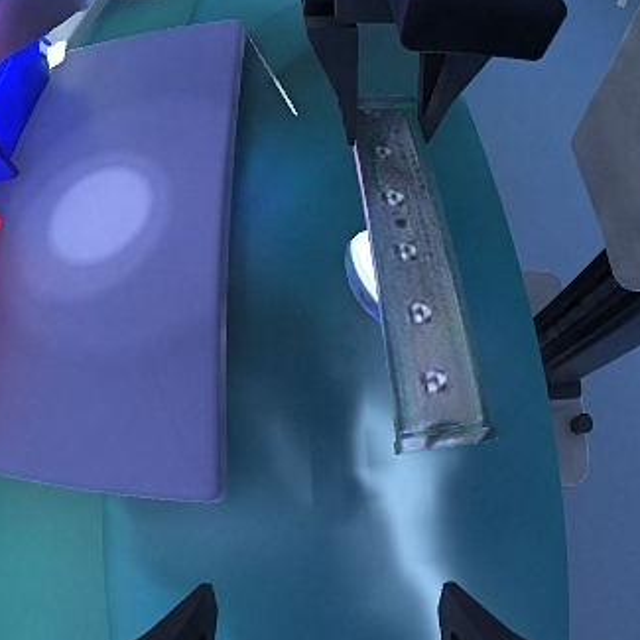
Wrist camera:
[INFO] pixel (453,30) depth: 86 millimetres
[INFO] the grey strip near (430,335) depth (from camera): 174 millimetres
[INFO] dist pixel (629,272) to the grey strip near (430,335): 211 millimetres
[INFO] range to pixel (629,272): 269 millimetres
